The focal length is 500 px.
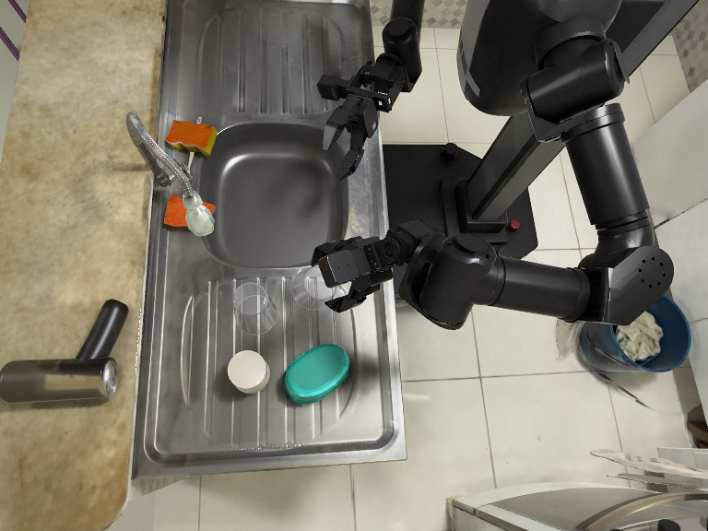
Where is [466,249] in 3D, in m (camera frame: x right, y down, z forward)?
(0.154, -0.022, 0.682)

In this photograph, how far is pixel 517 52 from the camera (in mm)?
841

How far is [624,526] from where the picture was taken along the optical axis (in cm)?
103.8

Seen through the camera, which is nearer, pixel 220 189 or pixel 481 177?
pixel 220 189

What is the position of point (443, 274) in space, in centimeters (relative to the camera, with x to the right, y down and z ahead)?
(12.3, 1.2, 68.7)

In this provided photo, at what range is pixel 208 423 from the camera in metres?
0.99

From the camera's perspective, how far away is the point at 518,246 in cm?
179.2

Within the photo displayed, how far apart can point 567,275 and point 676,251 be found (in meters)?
1.50

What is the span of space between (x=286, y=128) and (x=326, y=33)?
0.30 metres

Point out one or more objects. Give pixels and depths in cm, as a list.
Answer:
- painted cup [240, 373]: 94.6 cm
- hair dryer [86, 370]: 74.2 cm
- teal plastic tub [310, 379]: 97.6 cm
- tap [201, 226]: 74.1 cm
- blue bucket [673, 338]: 183.2 cm

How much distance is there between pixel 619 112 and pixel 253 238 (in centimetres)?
82.2

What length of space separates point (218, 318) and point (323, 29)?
2.664 feet

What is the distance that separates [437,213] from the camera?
180.3cm

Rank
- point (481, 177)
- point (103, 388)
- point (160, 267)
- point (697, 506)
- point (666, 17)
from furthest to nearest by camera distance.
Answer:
point (481, 177) > point (697, 506) > point (160, 267) > point (666, 17) > point (103, 388)

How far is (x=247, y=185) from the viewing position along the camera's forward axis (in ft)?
4.19

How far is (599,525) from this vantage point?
1.02m

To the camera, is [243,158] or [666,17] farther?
[243,158]

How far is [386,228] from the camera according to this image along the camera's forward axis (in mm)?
1153
